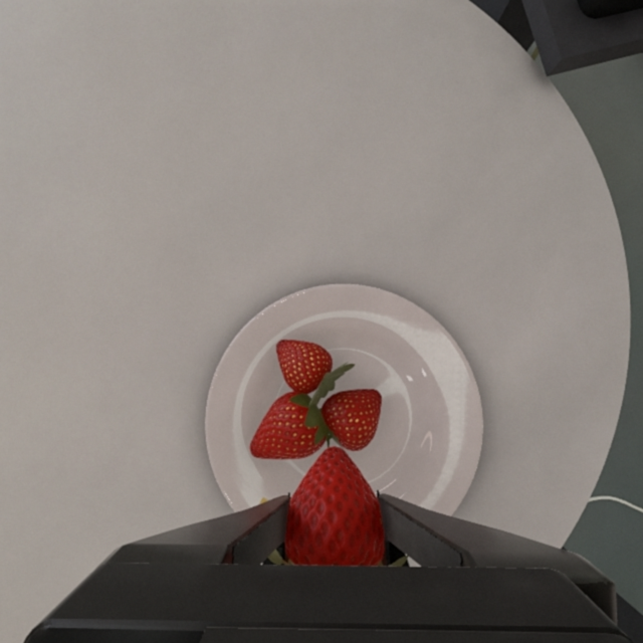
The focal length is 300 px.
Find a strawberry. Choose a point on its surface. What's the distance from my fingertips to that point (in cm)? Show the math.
Where the fingertips would meet: at (333, 512), depth ≈ 11.2 cm
Strawberry: at (343, 415), depth ≈ 15.2 cm
Ahead = object depth - fingertip depth = 15.2 - 11.2 = 4.0 cm
Right of the fingertips ≈ 0.7 cm
Down from the fingertips ≈ -2.4 cm
Total distance = √(ahead² + right² + down²) = √(4.0² + 0.7² + (-2.4)²) = 4.7 cm
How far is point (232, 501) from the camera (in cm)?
16.6
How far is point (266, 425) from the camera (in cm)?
15.4
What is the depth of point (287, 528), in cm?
9.4
